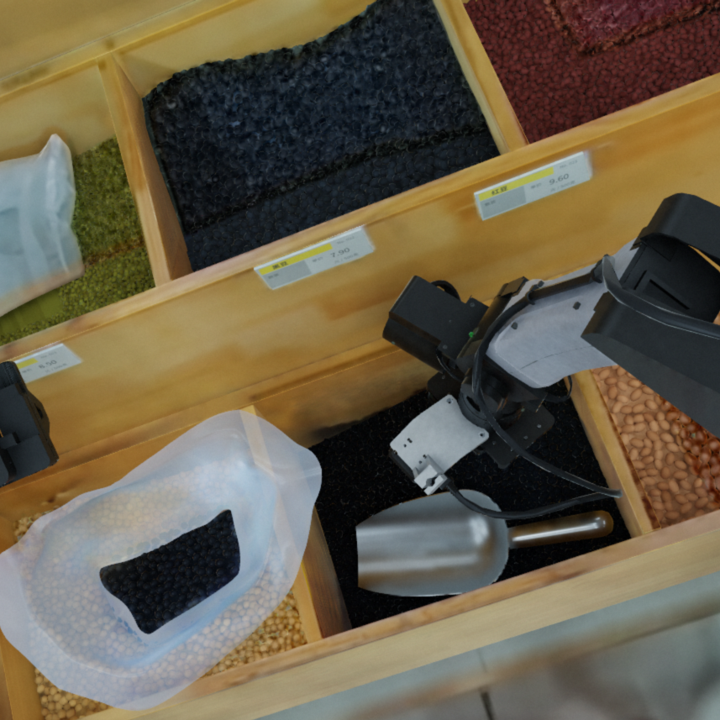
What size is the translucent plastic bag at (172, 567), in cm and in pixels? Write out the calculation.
Real size ≈ 30.5 cm
Edges: (24, 655), (321, 480)
Size in pixels = √((321 - 24)² + (655 - 480)²) = 345 px
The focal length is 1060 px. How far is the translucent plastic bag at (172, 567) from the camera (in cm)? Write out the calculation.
Depth = focal length × real size / size in pixels = 1060 × 30.5 / 345 = 93.7 cm
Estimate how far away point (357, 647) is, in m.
0.908
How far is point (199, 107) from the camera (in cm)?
96.9
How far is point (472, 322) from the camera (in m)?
0.817
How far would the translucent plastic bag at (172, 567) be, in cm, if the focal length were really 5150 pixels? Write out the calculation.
Depth = focal length × real size / size in pixels = 5150 × 30.5 / 345 = 455.3 cm
